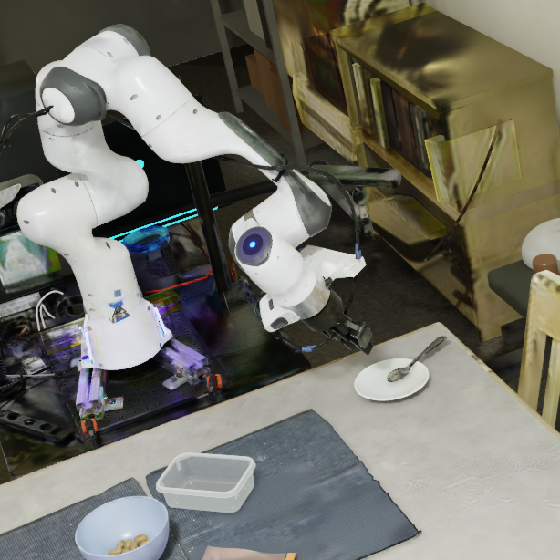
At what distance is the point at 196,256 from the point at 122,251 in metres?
0.56

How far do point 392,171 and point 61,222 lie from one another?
2.025 feet

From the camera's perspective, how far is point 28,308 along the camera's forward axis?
3.02m

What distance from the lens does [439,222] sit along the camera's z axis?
410.5 cm

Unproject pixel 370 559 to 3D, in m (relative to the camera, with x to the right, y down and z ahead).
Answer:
(0.138, 0.426, 2.100)

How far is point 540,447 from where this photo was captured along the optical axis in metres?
2.26

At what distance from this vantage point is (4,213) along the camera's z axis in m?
2.99

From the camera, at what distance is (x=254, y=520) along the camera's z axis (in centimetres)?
224.3

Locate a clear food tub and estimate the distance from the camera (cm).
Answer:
(194, 476), 238.1 cm

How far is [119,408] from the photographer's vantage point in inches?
104.83

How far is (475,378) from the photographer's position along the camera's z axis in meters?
2.48

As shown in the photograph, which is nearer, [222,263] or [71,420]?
[71,420]

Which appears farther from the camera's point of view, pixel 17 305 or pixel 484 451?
pixel 17 305

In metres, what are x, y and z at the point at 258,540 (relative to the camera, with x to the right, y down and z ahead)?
(-0.034, 0.414, 2.195)

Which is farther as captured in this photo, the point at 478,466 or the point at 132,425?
the point at 132,425

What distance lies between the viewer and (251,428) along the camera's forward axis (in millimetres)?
2492

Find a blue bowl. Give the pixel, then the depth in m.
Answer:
(142,514), 2.248 m

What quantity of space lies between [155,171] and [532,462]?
122.1 centimetres

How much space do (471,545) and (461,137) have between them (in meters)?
1.86
